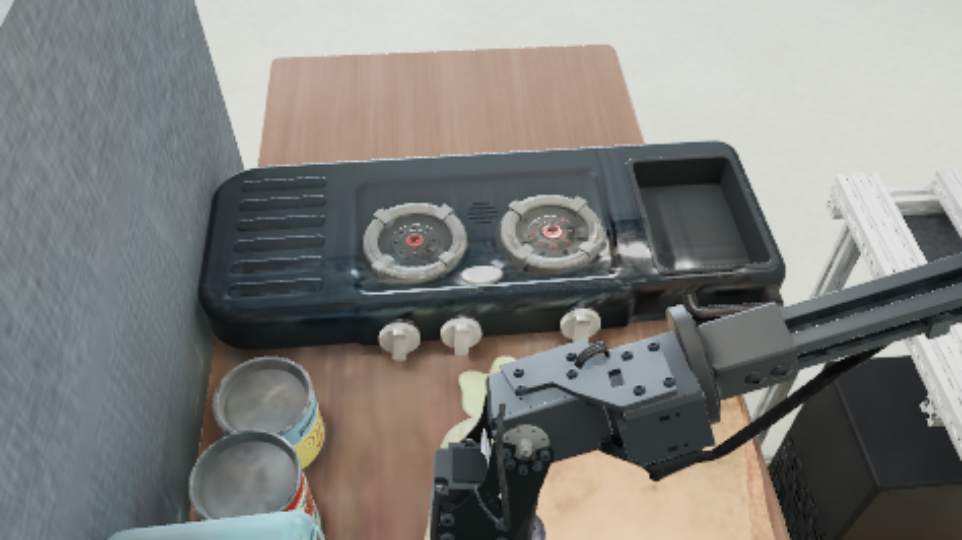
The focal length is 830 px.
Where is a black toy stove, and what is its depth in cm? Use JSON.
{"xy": [662, 201], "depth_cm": 75.0}
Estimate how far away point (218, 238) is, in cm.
67.8
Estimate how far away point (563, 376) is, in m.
0.340
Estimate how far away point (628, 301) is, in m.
0.653
